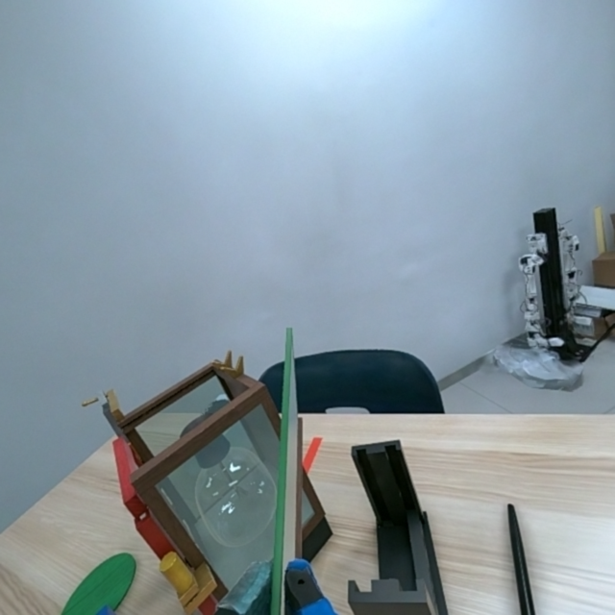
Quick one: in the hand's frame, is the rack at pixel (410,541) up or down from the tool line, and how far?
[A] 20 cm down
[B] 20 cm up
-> A
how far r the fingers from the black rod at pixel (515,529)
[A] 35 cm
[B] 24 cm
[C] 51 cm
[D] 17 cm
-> A
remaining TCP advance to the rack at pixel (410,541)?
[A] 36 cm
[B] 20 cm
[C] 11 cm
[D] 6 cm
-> B
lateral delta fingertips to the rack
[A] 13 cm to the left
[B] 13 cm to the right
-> B
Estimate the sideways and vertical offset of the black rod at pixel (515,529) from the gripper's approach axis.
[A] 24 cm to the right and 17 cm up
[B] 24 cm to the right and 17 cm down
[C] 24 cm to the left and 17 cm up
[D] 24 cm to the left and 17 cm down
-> B
